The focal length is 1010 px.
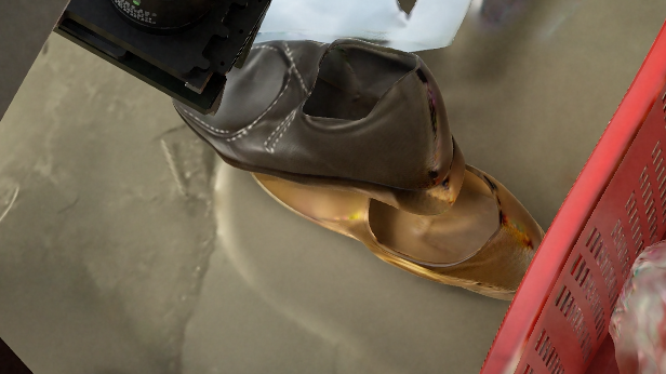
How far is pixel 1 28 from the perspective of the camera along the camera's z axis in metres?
0.269

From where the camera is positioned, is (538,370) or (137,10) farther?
(538,370)

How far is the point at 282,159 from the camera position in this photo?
0.760m

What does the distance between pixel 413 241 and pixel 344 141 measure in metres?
0.108

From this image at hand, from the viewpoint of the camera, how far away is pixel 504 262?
709mm

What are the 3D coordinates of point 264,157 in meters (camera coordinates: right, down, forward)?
(-0.052, -0.023, 0.774)

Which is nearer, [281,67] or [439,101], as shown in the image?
[439,101]

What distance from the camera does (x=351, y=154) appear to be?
0.714 metres

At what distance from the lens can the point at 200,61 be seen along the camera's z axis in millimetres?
505

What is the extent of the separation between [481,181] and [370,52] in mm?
127

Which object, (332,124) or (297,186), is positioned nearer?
(332,124)

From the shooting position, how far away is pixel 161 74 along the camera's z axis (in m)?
0.523

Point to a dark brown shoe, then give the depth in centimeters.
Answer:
(324, 99), 78.2 centimeters

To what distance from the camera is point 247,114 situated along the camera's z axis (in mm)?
781

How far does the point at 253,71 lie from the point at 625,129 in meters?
0.344

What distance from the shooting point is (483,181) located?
28.54 inches

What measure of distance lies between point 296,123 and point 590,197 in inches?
10.32

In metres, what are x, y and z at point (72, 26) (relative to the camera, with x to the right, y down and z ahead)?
(-0.132, -0.082, 0.514)
